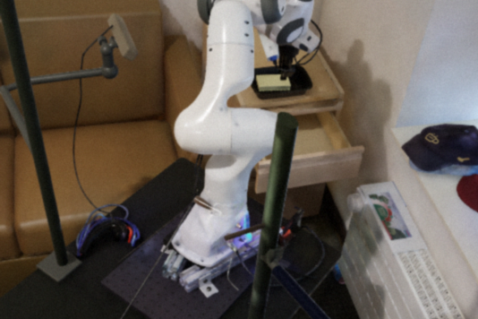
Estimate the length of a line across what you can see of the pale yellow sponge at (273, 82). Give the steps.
True span ≈ 11.8 cm
Edge pixels: (257, 82), (289, 82)
Apparent span = 289 - 257 = 32 px
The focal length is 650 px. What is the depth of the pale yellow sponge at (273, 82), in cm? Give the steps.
Depth = focal length × true span / apparent span = 650 × 11.8 / 32 = 239.7 cm
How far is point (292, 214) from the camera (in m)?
2.763
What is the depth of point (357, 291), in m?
2.380
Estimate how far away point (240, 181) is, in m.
1.582
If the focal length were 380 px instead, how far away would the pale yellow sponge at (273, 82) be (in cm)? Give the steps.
Depth = focal length × true span / apparent span = 380 × 11.8 / 32 = 140.1 cm
